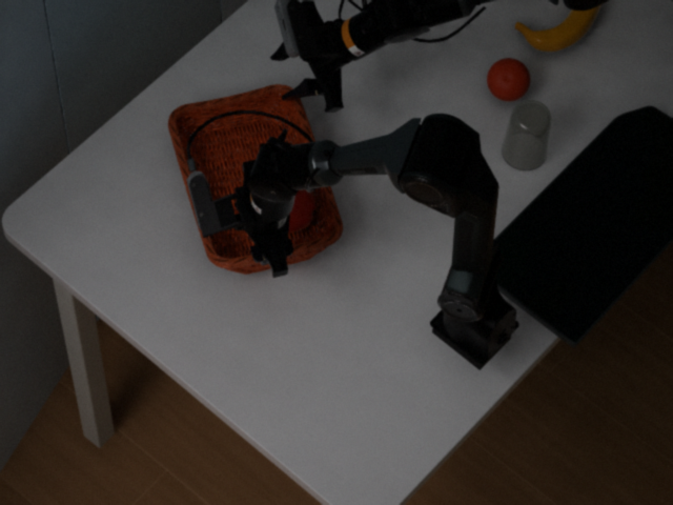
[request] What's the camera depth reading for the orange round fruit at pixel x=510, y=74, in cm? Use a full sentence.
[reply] Measured from the camera, the orange round fruit at pixel x=510, y=74 is 289 cm away.
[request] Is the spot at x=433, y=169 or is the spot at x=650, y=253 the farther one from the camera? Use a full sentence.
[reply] Of the spot at x=433, y=169 and the spot at x=650, y=253, the one with the larger depth is the spot at x=650, y=253.
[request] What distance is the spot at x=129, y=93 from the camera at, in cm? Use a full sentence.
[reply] The depth of the spot at x=129, y=93 is 316 cm.
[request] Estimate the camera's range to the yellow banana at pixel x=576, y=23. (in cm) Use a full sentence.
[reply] The depth of the yellow banana at pixel x=576, y=23 is 296 cm.
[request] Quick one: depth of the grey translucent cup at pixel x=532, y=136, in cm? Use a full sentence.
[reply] Along the camera's viewing axis, the grey translucent cup at pixel x=532, y=136 is 279 cm out.
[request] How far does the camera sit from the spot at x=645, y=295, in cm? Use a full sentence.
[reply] From the lens, the spot at x=645, y=295 is about 363 cm away.
